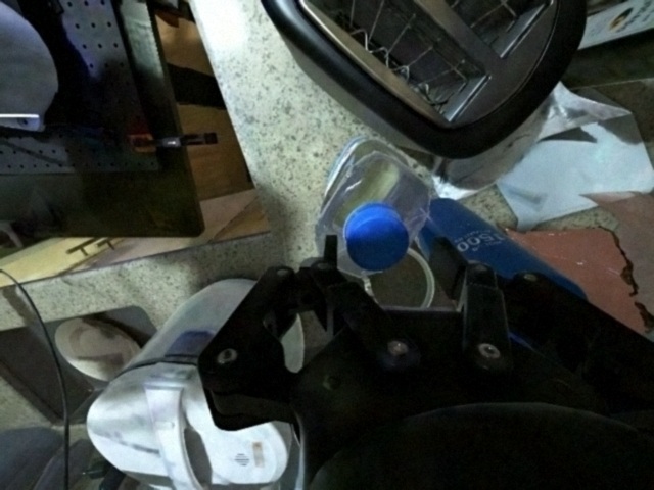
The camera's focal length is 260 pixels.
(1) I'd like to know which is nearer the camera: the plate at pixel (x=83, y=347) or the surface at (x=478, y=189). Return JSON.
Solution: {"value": "surface at (x=478, y=189)"}
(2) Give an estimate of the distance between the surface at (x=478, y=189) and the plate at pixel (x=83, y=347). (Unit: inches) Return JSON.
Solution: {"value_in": 44.5}
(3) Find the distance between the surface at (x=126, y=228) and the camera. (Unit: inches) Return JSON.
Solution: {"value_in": 22.0}
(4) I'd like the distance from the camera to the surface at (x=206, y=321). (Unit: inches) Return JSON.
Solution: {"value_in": 14.9}
